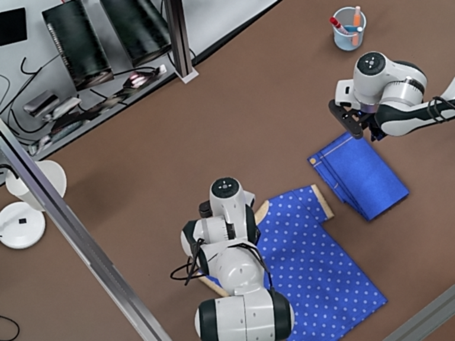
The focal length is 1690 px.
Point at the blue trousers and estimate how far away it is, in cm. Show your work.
Position in the image: (355, 182)
Opposite edges: (330, 142), (386, 208)
Size in pixels = sqrt((386 - 330)^2 + (208 - 142)^2) = 87 px
Real size ≈ 24.4 cm
Depth = focal length * real size / size in pixels = 1690 * 24.4 / 87 = 474.0 cm
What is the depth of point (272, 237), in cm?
453.6
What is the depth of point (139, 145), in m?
4.673
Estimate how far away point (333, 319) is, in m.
4.433
